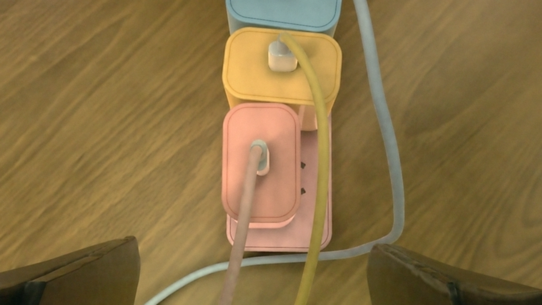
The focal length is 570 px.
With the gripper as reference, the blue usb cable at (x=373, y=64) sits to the right.
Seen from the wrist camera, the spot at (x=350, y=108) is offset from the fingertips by 4 centimetres to the right.
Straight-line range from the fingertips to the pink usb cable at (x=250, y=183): 2 centimetres.
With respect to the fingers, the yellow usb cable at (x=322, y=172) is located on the right.
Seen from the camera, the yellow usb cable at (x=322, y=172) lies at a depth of 15 centimetres.
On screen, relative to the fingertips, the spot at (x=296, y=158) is higher.
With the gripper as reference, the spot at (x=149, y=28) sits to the left.
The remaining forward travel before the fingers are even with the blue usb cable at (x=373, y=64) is 3 centimetres.
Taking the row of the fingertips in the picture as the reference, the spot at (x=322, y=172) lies above it.
